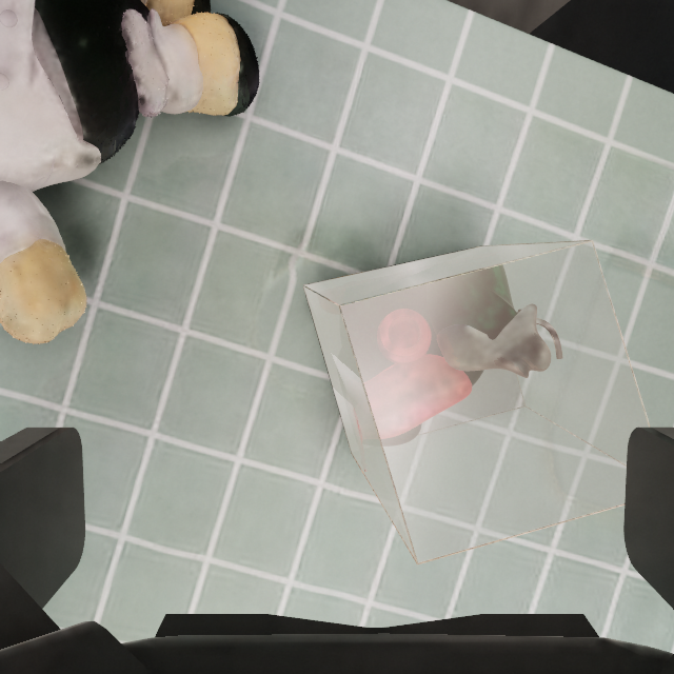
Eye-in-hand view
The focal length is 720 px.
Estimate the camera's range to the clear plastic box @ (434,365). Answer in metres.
~0.211 m.
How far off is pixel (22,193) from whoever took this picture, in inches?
~10.1 in.
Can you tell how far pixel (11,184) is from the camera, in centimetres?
~25.4 cm.
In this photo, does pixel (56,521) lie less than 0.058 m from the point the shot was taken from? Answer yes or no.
No.
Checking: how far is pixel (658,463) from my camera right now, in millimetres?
~102 mm.
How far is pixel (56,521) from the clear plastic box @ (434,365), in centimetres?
~12.9 cm.
